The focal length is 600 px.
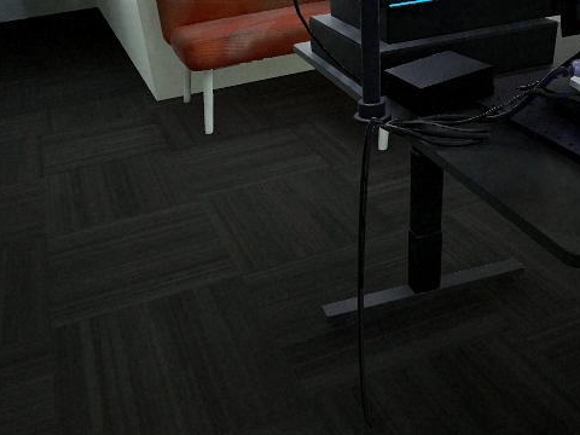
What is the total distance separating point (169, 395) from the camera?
1.552 m

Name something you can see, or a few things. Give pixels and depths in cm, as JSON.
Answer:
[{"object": "cord", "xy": [453, 144], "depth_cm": 82.7}, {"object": "black box", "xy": [448, 82], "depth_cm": 91.7}]

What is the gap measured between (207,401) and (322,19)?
967 millimetres

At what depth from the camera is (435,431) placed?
1.384 m

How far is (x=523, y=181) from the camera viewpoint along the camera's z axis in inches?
28.63

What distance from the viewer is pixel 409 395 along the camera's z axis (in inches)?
58.43

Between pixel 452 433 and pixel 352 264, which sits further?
pixel 352 264

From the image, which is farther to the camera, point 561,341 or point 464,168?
point 561,341

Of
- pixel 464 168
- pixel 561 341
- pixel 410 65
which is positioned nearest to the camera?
pixel 464 168

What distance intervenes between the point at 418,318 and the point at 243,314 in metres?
0.520

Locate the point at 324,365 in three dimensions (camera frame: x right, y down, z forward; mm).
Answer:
(92, 396, 1599)

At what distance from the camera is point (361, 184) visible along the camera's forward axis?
992 millimetres

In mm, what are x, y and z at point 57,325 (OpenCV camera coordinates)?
(-720, 335, 1845)

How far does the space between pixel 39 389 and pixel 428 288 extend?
1119mm

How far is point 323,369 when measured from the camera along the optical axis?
158.8 centimetres

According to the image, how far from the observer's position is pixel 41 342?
178.1 cm

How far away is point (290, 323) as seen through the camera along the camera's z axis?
176.0 centimetres

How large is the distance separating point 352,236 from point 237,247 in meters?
0.414
